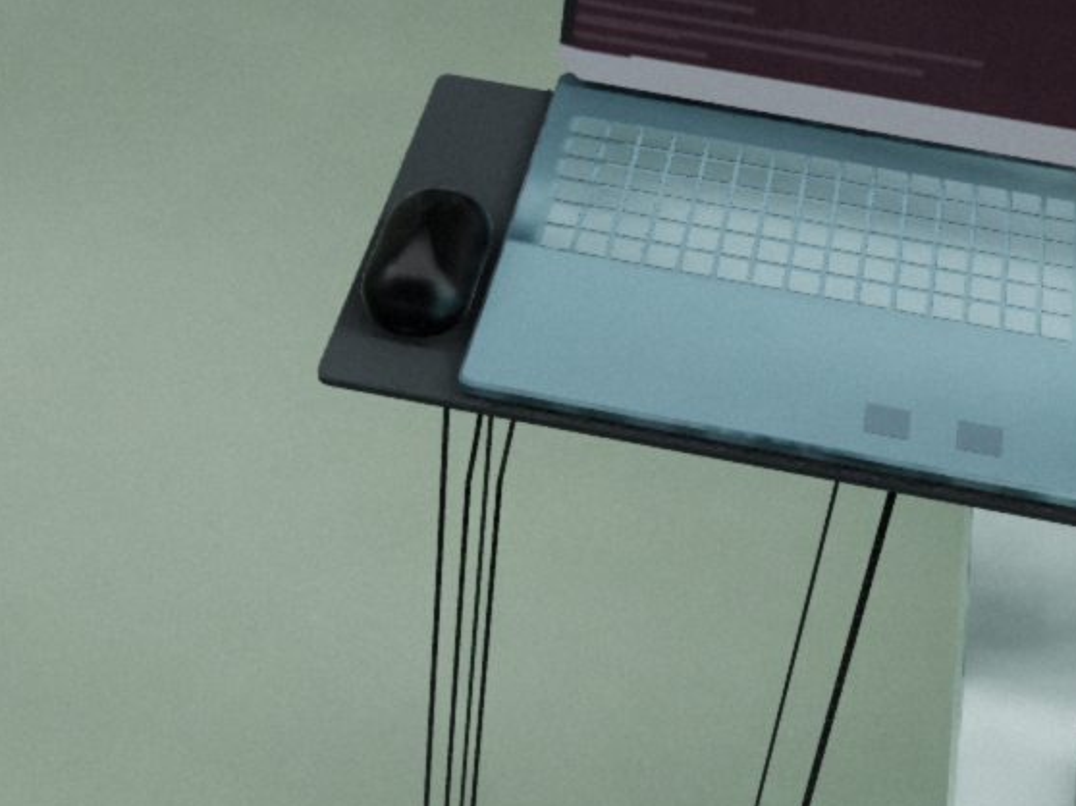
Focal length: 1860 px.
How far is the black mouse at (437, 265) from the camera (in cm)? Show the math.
Actual size ≈ 5.4 cm
Endpoints: (376, 244), (478, 279)
Apparent size = √((478 − 376)² + (279 − 244)²) = 108 px
Depth = focal length × actual size / apparent size = 1860 × 5.4 / 108 = 93.0 cm
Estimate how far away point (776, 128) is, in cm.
104.8
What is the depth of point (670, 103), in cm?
105.7
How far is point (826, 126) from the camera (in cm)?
105.2
